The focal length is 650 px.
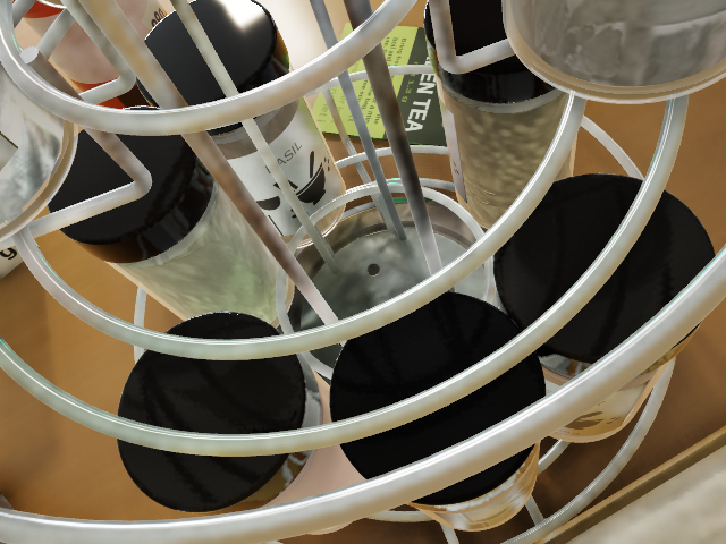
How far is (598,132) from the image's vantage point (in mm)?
217

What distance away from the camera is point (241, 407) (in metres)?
0.14

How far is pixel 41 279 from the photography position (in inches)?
4.62

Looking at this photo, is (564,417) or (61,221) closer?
(564,417)

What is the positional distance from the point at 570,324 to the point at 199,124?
0.279ft

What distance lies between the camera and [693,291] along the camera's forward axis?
6.3cm

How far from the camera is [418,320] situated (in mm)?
140

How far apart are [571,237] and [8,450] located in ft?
0.80

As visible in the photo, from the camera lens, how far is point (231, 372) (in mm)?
144

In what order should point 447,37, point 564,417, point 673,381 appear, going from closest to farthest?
point 564,417 → point 447,37 → point 673,381

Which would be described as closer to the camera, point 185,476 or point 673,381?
point 185,476

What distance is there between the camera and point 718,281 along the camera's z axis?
63mm

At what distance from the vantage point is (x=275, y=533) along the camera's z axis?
2.47 inches

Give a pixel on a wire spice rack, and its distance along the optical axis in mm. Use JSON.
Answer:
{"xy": [344, 287], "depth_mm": 255}

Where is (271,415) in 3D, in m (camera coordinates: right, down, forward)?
(-0.019, 0.030, 0.138)

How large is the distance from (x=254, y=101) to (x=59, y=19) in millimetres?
93

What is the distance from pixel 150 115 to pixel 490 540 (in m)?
0.18

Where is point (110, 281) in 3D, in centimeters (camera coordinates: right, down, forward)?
(-11.3, 0.4, 29.2)
